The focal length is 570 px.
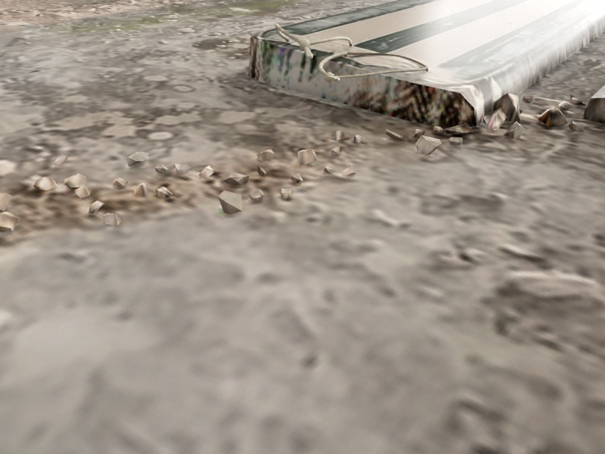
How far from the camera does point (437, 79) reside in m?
0.257

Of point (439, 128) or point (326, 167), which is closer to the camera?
point (326, 167)

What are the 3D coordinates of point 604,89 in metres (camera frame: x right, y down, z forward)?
(0.149, -0.068, 0.281)

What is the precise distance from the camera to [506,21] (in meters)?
0.391

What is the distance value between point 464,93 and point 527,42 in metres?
0.123

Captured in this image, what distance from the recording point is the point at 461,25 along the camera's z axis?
0.367 m

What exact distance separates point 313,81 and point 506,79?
0.317 feet

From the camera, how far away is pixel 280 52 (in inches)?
11.21

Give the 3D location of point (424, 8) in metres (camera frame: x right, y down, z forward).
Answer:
(0.087, -0.157, 0.408)

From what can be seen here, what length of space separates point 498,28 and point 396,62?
0.132 meters

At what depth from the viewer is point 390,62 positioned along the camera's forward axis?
27.6 centimetres

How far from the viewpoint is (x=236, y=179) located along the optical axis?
0.625 feet

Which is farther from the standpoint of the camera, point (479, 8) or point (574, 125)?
point (479, 8)

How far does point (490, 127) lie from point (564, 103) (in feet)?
0.184

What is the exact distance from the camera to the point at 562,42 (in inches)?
14.51

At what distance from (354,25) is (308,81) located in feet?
0.273

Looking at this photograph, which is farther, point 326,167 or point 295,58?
point 295,58

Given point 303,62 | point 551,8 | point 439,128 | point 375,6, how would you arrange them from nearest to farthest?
point 439,128
point 303,62
point 375,6
point 551,8

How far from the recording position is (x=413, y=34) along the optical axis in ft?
1.094

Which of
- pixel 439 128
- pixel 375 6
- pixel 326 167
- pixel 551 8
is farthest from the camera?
pixel 551 8

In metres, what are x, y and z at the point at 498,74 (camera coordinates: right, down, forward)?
(0.096, -0.075, 0.279)

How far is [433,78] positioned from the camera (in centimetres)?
25.8

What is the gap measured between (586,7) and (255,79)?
0.323m
